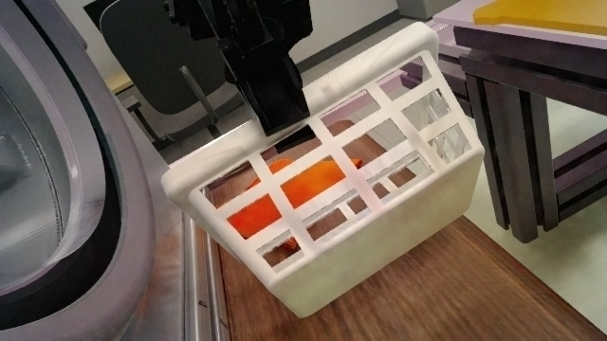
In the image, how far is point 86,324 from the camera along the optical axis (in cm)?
11.1

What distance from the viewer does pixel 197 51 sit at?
1855 millimetres

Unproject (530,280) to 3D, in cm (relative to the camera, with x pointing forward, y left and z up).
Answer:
(19.6, -11.7, -5.7)

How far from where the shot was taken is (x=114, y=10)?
1598 millimetres

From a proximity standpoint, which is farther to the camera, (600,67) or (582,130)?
(582,130)

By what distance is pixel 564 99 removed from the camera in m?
0.22

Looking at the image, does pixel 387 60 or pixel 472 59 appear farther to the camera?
pixel 472 59

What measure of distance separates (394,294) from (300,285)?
3.34 inches

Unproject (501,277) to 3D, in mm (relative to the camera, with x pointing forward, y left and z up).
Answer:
(204, -106, -57)

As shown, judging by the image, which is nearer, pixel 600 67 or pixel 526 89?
pixel 600 67

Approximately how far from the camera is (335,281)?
0.18m

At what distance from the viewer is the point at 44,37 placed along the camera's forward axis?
0.22 metres

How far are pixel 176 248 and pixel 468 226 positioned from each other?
195 millimetres

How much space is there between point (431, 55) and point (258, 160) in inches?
3.79

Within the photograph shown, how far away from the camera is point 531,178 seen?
33.9 centimetres

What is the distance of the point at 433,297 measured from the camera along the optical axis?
21.0 centimetres

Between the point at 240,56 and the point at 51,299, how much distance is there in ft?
0.37

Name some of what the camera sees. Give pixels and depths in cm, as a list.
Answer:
- white plastic basket [311, 280]: 16.5 cm
